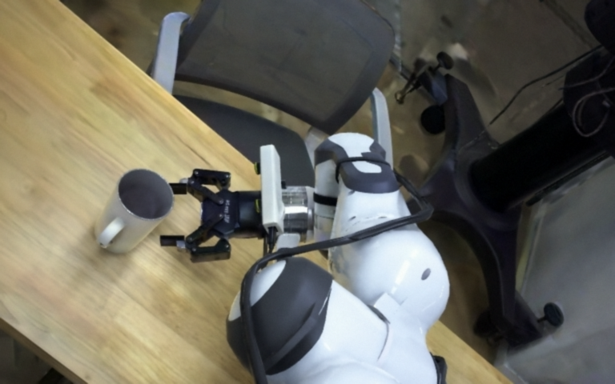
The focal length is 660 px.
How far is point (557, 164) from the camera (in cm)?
213.6
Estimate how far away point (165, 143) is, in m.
1.161
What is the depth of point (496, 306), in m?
2.193
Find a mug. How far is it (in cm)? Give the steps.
Position in the image: (132, 219)
Edge pixels: (108, 198), (157, 225)
Size in the image = √((157 - 108)² + (225 - 198)²) = 56 px
Actual size ≈ 8.0 cm
Distance = focal length × actual size / size in the image = 660 × 8.0 / 56 = 94.3 cm
